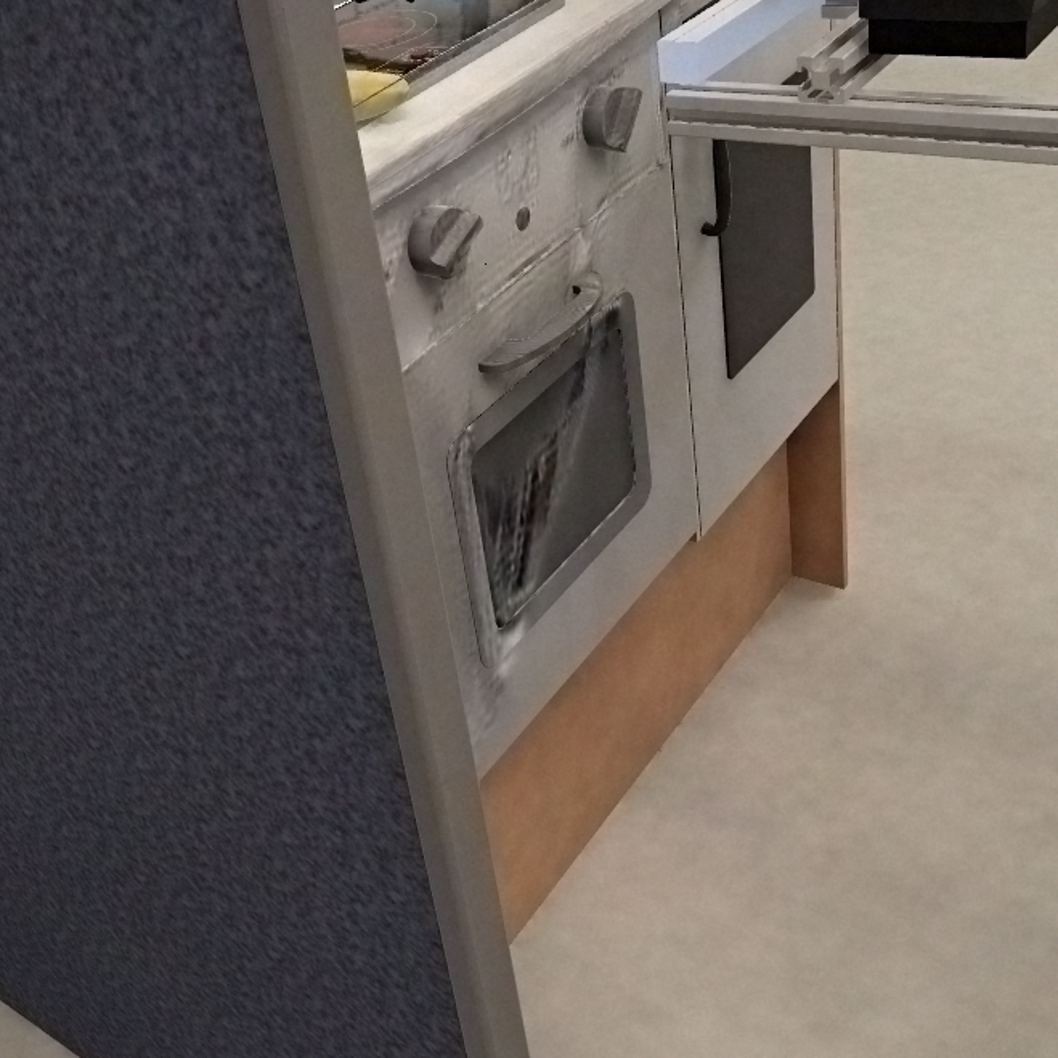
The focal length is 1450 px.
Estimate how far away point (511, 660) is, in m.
0.937
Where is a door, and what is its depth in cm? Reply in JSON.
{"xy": [765, 217], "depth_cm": 111.4}
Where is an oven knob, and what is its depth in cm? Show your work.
Location: (435, 231)
Edge pixels: (430, 275), (453, 207)
Apparent size = √((453 − 430)² + (275 − 207)²) = 72 px
Physical size ≈ 3.9 cm
Distance = focal length × physical size / apparent size = 1450 × 3.9 / 72 = 78.5 cm
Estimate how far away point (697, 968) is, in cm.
107.7
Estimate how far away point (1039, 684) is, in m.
1.259
